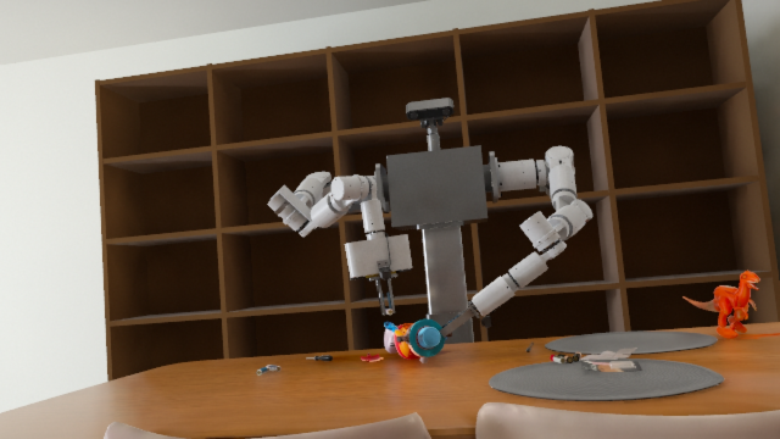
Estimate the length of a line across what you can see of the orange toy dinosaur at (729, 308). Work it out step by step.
Physical size ≈ 11.7 cm
Opposite edges: (720, 285), (738, 331)
Size in the image = √((738 - 720)² + (331 - 285)²) = 49 px
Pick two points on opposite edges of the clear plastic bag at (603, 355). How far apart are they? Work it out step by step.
Physical size ≈ 11.6 cm
Opposite edges: (580, 359), (633, 352)
Size in the image = √((633 - 580)² + (359 - 352)²) = 53 px
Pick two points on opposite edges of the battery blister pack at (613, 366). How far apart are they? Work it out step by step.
Physical size ≈ 10.9 cm
Opposite edges: (581, 366), (640, 366)
Size in the image = 640 - 581 = 59 px
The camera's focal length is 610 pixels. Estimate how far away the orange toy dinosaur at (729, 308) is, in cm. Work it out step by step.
Distance = focal length × physical size / size in the image = 610 × 11.7 / 49 = 145.7 cm
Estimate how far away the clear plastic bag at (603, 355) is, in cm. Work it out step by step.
Distance = focal length × physical size / size in the image = 610 × 11.6 / 53 = 133.5 cm
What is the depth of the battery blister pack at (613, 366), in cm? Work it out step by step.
Distance = focal length × physical size / size in the image = 610 × 10.9 / 59 = 112.7 cm
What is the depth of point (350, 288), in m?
2.812
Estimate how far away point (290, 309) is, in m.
2.831
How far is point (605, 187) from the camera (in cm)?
271.0
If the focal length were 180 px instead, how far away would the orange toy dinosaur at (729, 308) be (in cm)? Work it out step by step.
Distance = focal length × physical size / size in the image = 180 × 11.7 / 49 = 43.0 cm
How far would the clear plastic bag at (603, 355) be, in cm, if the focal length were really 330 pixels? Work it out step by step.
Distance = focal length × physical size / size in the image = 330 × 11.6 / 53 = 72.2 cm
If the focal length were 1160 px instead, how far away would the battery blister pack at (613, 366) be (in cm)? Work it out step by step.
Distance = focal length × physical size / size in the image = 1160 × 10.9 / 59 = 214.3 cm
